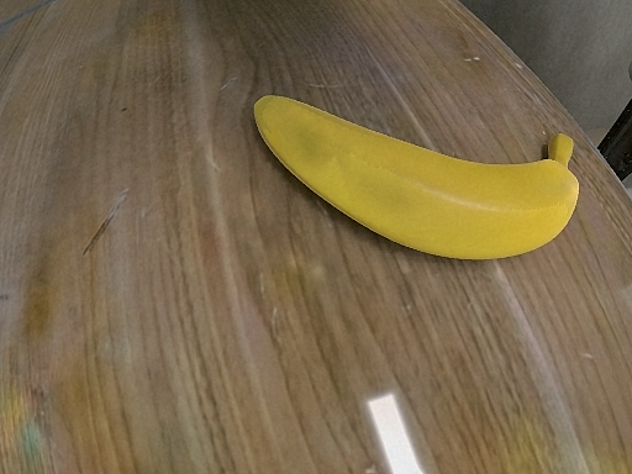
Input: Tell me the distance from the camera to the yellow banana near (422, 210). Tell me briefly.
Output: I'd estimate 4.9 inches.
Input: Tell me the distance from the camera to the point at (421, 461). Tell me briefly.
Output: I'd estimate 4.5 inches.
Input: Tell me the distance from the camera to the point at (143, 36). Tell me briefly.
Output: I'd estimate 9.8 inches.
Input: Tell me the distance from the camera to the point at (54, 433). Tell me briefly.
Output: I'd estimate 4.7 inches.
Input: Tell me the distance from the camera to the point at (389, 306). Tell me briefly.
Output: I'd estimate 5.6 inches.
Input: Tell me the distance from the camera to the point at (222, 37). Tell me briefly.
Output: I'd estimate 9.3 inches.
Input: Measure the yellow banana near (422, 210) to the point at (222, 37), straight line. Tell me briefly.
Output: I get 7.9 inches.
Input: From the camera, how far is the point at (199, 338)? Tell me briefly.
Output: The camera is 5.5 inches from the point at (199, 338).
